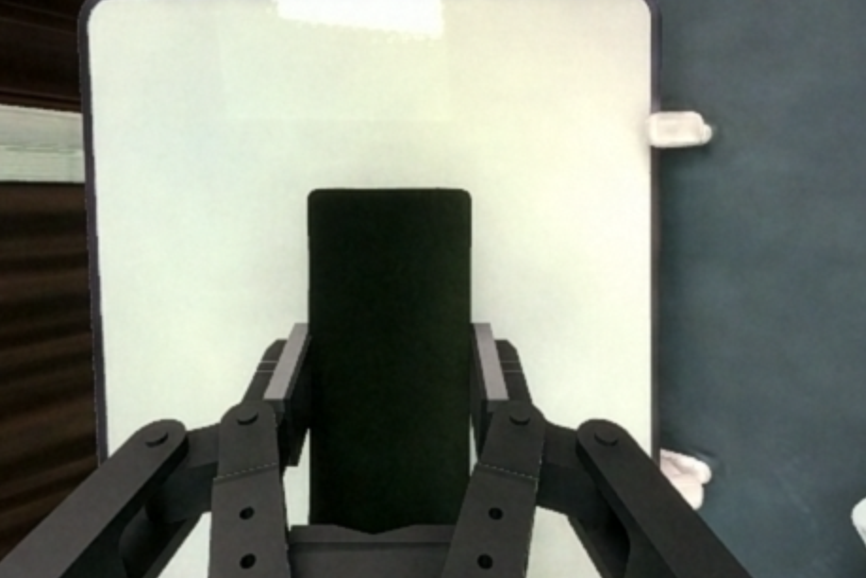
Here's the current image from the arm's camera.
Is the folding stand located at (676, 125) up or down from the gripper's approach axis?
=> up
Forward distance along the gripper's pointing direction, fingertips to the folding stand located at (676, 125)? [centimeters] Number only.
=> 6.1
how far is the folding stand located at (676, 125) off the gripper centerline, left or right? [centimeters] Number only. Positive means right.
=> 10.6
